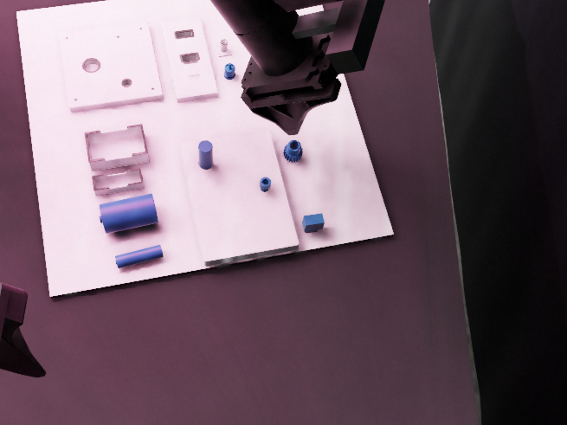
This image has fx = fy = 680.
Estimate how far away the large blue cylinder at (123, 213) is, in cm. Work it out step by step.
Actual size ≈ 6.2 cm
Endpoints: (99, 219), (155, 207)
Size in the image = √((155 − 99)² + (219 − 207)²) = 57 px
Distance from the camera = focal length × actual size ÷ size in the image = 680 × 6.2 ÷ 57 = 74.0 cm
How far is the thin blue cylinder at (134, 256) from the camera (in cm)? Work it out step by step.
Actual size ≈ 5.0 cm
Endpoints: (116, 262), (161, 250)
Size in the image = √((161 − 116)² + (262 − 250)²) = 47 px
Distance from the camera = focal length × actual size ÷ size in the image = 680 × 5.0 ÷ 47 = 72.3 cm
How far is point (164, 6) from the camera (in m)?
0.863
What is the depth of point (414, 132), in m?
0.828
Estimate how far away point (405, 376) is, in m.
0.716
